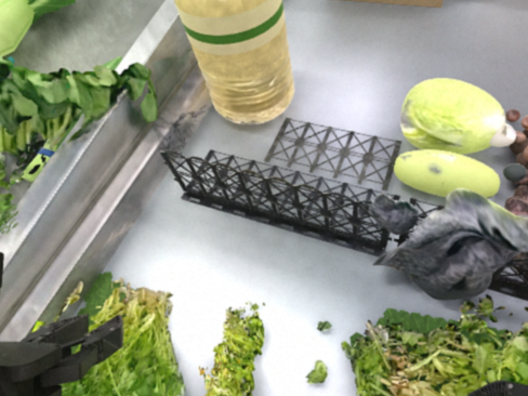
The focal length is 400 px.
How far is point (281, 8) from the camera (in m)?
0.640
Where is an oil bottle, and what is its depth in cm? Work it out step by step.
Pixel: (231, 61)
Edges: (188, 38), (285, 24)
Size in the image = √((285 - 188)² + (38 - 24)²) = 98 px
Real size ≈ 15.8 cm
Distance = focal length × real size / size in the image = 400 × 15.8 / 98 = 64.5 cm
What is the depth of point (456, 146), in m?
0.637
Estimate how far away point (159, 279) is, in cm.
62.0
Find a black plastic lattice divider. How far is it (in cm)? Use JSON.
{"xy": [355, 239], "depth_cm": 61.6}
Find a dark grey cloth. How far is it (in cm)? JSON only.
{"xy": [490, 233], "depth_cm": 42.5}
